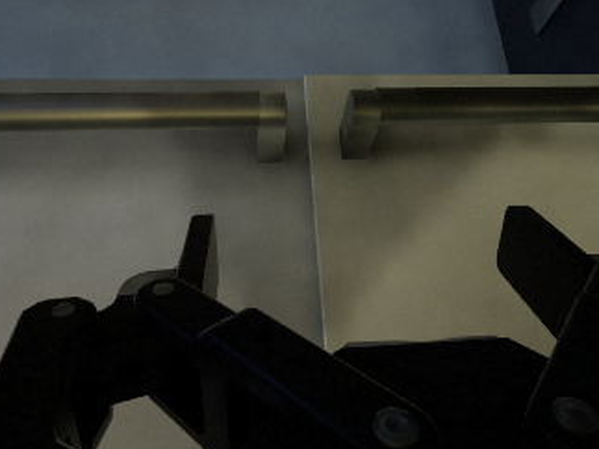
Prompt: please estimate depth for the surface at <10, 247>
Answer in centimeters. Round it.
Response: ~21 centimeters

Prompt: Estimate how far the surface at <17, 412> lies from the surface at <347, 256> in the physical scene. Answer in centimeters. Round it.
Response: ~15 centimeters

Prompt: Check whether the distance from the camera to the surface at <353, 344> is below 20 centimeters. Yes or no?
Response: Yes

